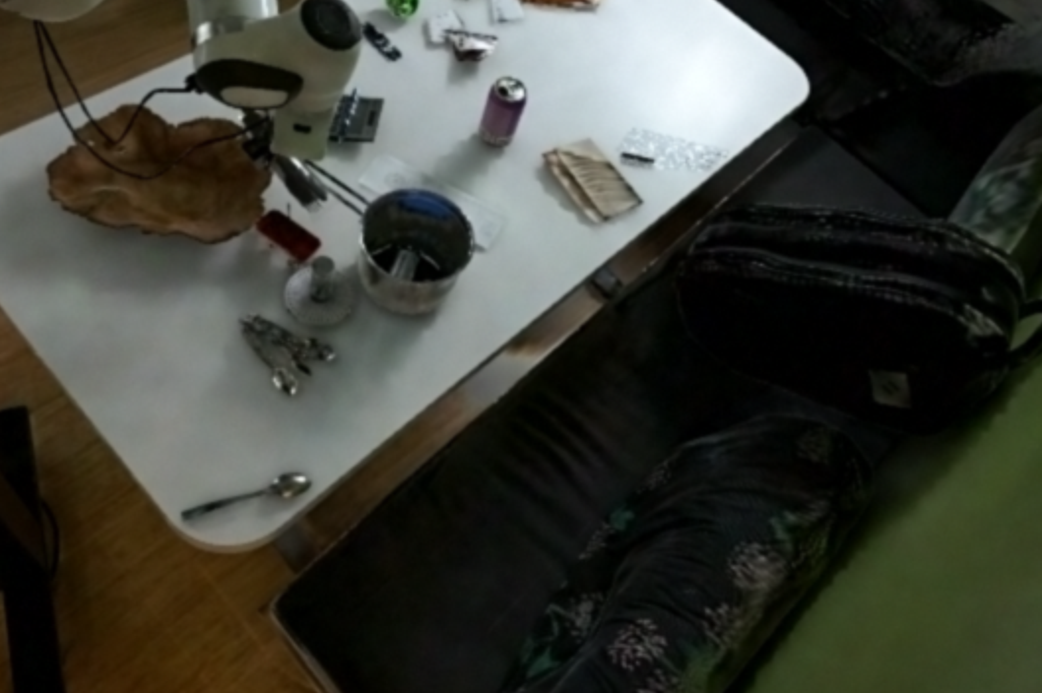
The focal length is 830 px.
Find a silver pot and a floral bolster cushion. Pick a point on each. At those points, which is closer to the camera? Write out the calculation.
Silver pot: pixel (390, 223), depth ≈ 131.3 cm
Floral bolster cushion: pixel (643, 611), depth ≈ 114.2 cm
Comparison: 114.2 < 131.3
Answer: floral bolster cushion
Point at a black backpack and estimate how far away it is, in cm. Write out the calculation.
Location: (857, 302)
Edges: (830, 409), (894, 216)
Size in the image = √((894 − 830)² + (409 − 216)²) = 203 px
Real size ≈ 34.7 cm
Depth = focal length × real size / size in the image = 830 × 34.7 / 203 = 141.9 cm
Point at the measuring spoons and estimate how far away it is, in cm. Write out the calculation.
Location: (282, 377)
Edges: (255, 317), (311, 375)
Size in the image = √((311 − 255)² + (375 − 317)²) = 81 px
Real size ≈ 12.2 cm
Depth = focal length × real size / size in the image = 830 × 12.2 / 81 = 125.0 cm
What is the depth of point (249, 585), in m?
1.692
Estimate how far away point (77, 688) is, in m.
1.535
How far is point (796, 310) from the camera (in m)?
1.372
